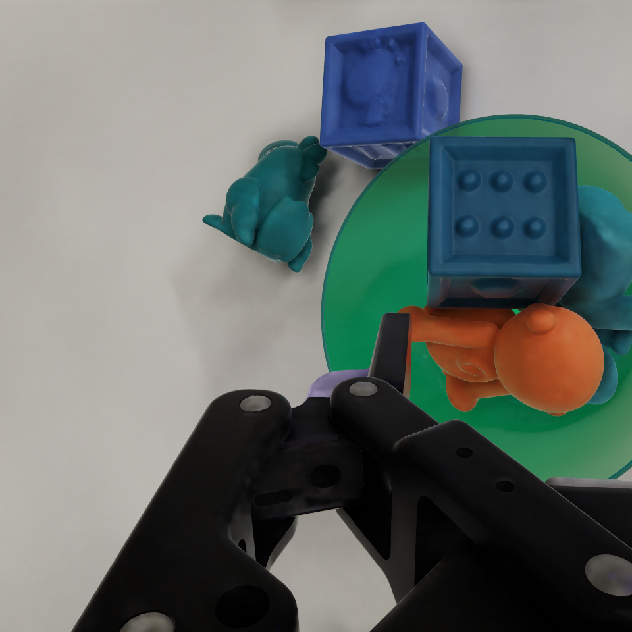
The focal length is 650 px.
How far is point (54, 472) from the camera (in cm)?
47.0
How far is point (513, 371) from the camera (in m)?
0.26
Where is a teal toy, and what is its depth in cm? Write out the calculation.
Pixel: (261, 218)
Edges: (249, 248), (313, 135)
Size in the image = √((313 - 249)² + (248 - 135)²) = 130 px
True size ≈ 7.3 cm
Distance from the camera = focal length · true size / size in the image = 650 · 7.3 / 130 = 36.5 cm
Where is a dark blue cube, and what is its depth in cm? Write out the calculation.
Pixel: (492, 194)
Edges: (427, 222), (579, 222)
Size in the image = 579 - 427 = 152 px
True size ≈ 5.4 cm
Distance from the camera = focal length · true size / size in the image = 650 · 5.4 / 152 = 23.1 cm
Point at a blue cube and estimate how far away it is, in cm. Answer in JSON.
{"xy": [400, 79], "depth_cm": 30.4}
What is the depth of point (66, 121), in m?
0.47
